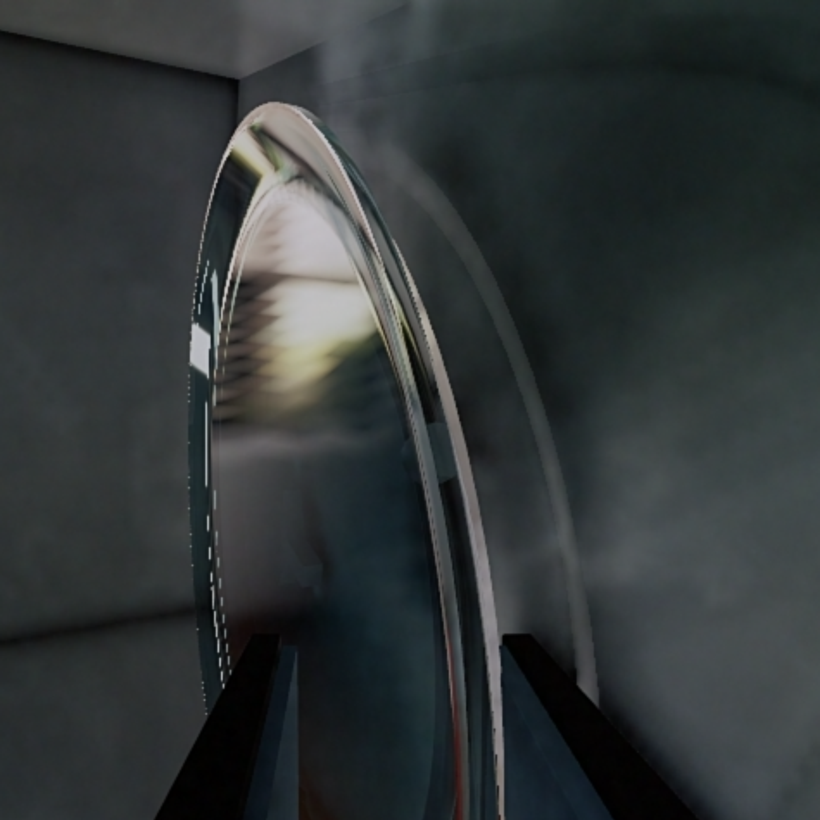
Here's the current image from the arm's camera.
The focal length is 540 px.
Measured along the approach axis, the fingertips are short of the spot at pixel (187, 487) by 21.6 cm.
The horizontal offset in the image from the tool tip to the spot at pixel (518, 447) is 2.0 cm right.
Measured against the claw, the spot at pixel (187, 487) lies left.
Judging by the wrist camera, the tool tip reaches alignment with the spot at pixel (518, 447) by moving up.
